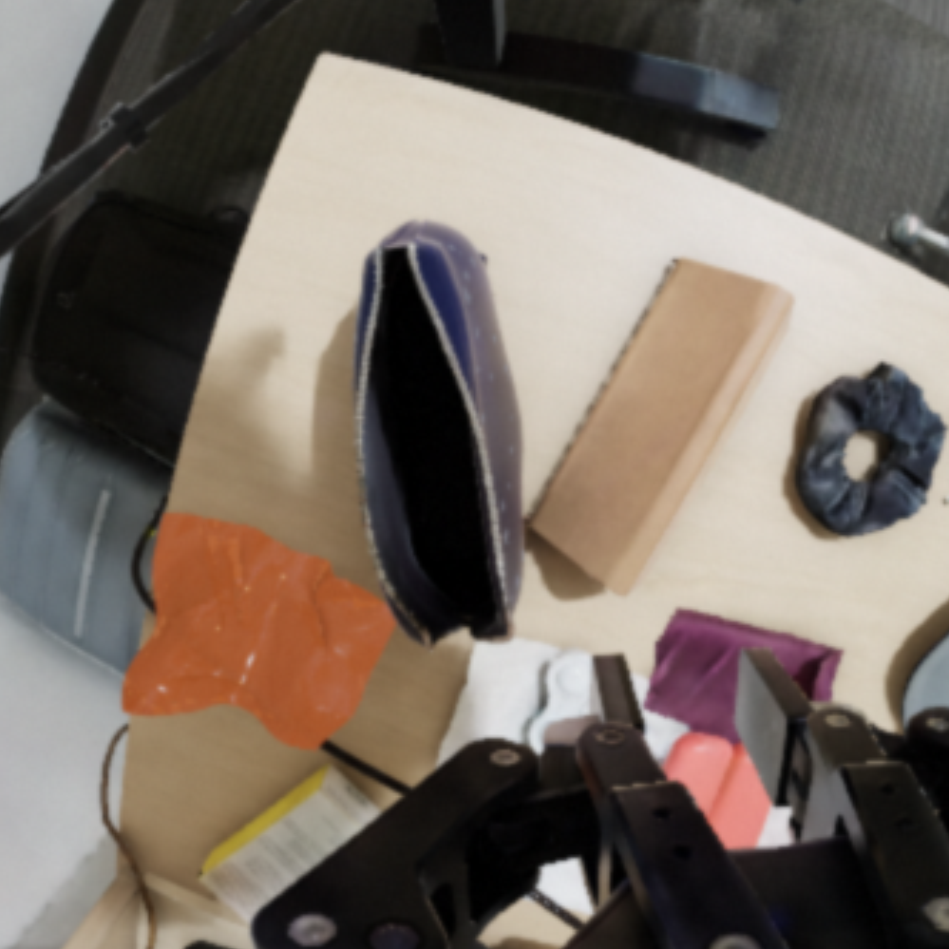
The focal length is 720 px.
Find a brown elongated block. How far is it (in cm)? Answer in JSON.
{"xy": [696, 369], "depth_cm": 32.5}
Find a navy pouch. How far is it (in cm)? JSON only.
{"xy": [408, 332], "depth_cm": 35.6}
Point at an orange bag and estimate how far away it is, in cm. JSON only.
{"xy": [300, 631], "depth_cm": 34.1}
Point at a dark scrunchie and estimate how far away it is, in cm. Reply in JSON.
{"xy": [904, 494], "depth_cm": 36.2}
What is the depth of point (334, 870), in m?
0.08
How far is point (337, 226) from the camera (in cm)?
36.1
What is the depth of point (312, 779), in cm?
39.0
